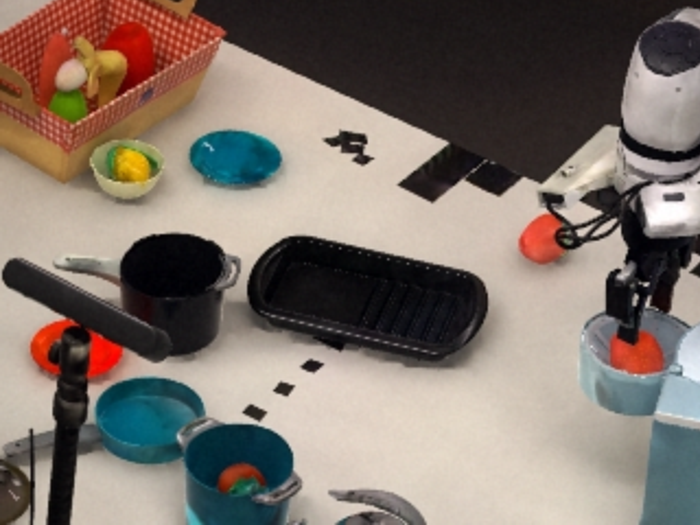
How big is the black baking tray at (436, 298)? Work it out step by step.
Actual size ≈ 25.6 cm
Edges: (251, 272), (480, 324)
Size in pixels = √((480 − 251)² + (324 − 272)²) = 235 px
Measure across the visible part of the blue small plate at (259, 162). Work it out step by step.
Actual size ≈ 10.3 cm
Edges: (190, 156), (282, 156)
Size in pixels = 282 − 190 = 92 px
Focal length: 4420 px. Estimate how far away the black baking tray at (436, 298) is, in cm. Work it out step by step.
Depth = focal length × actual size / size in pixels = 4420 × 25.6 / 235 = 481.5 cm
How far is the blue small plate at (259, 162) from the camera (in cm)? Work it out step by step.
Depth = focal length × actual size / size in pixels = 4420 × 10.3 / 92 = 494.8 cm
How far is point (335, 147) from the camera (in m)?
5.03
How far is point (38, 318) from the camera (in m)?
4.74
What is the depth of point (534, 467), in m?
4.62
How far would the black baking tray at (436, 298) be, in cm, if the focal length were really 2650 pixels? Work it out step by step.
Depth = focal length × actual size / size in pixels = 2650 × 25.6 / 235 = 288.7 cm
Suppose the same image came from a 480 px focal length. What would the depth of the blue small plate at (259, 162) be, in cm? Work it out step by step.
Depth = focal length × actual size / size in pixels = 480 × 10.3 / 92 = 53.7 cm
